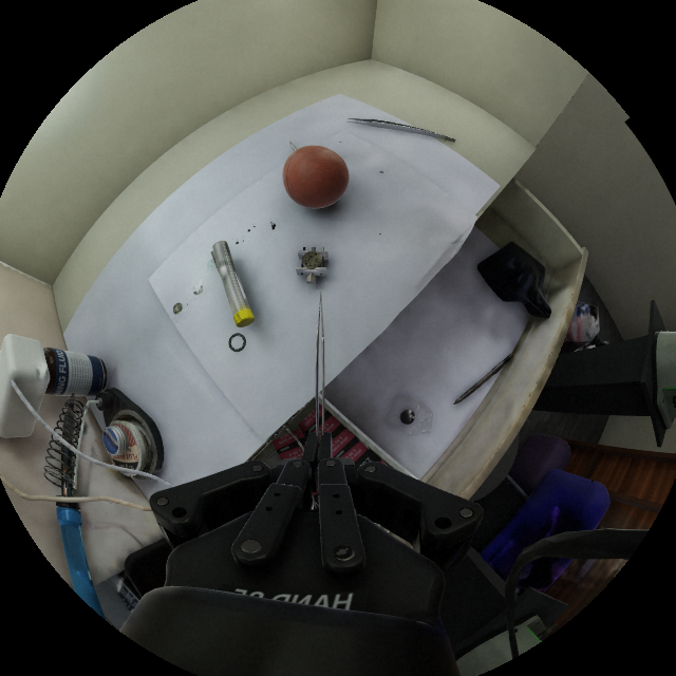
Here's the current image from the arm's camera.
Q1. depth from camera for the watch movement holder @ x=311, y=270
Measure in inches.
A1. 8.0 in.

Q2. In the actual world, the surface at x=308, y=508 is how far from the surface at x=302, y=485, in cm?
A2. Roughly 2.4 cm.

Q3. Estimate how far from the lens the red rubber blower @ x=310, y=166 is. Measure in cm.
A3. 17.1 cm, roughly.

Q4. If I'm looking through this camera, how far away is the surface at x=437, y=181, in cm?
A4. About 24.2 cm.

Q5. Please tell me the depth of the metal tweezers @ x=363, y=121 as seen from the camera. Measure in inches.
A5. Close to 9.9 in.

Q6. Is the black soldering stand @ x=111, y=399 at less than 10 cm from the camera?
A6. No

